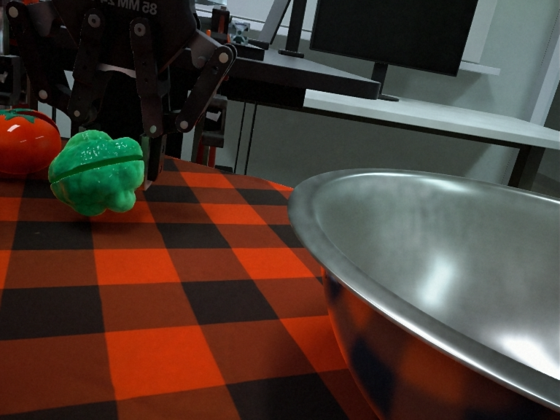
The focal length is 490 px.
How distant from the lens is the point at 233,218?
35.6 centimetres

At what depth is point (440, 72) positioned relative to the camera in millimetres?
1935

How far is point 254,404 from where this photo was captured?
7.11 inches

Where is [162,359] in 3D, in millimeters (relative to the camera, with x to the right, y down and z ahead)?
(-46, 59, 195)

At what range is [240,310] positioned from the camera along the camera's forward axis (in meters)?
0.239

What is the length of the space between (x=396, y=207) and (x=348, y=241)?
3.8 cm

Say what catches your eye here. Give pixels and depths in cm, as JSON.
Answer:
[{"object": "red tomato", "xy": [32, 113], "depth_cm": 35.6}]

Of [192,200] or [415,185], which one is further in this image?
[192,200]

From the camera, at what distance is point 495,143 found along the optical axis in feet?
6.352

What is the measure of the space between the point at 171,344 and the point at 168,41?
176mm

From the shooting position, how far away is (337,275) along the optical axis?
0.121 meters

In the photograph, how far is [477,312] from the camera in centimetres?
24.9

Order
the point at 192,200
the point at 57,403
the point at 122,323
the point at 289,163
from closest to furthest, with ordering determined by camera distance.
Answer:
the point at 57,403 < the point at 122,323 < the point at 192,200 < the point at 289,163

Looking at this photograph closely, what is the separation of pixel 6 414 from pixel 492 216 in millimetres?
228

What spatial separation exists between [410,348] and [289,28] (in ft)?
3.267

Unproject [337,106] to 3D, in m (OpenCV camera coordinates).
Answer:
(0.171, -0.308, 1.476)

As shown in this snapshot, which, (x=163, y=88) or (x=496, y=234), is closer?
(x=496, y=234)

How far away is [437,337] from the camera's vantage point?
0.100 metres
